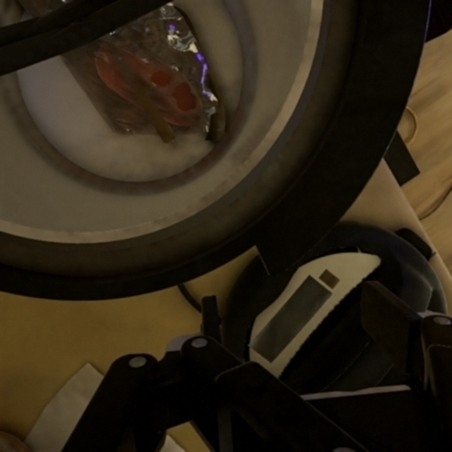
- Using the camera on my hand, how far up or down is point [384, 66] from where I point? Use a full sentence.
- Viewed through the wrist-mounted camera, point [384, 66] is displaced vertically from the gripper's boresight by 10.4 cm up.
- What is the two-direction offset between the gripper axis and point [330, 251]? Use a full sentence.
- In the tool frame, pointing the fingers straight at point [330, 251] calls for a shift of 9.6 cm right and 4.0 cm down.
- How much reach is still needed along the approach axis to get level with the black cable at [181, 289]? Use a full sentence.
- The forward distance from the fingertips along the gripper's pointing direction to the black cable at [181, 289] is 21.1 cm.
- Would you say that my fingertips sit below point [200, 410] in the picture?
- No.
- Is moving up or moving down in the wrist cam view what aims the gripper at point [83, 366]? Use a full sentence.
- For pointing at point [83, 366], the required shift in the wrist image is down.
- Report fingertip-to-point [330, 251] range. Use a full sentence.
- Point [330, 251] sits 23.2 cm from the gripper's fingertips.
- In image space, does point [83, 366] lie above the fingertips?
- No.
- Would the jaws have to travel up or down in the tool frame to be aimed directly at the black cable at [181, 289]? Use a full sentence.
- For pointing at the black cable at [181, 289], the required vertical shift in the gripper's frame is down.
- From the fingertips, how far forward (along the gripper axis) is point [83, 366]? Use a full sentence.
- Counting only the direction the gripper points, point [83, 366] is ahead of the jaw tips by 23.6 cm.
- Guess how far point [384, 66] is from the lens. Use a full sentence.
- The distance from the camera to point [384, 66] is 16.6 cm.
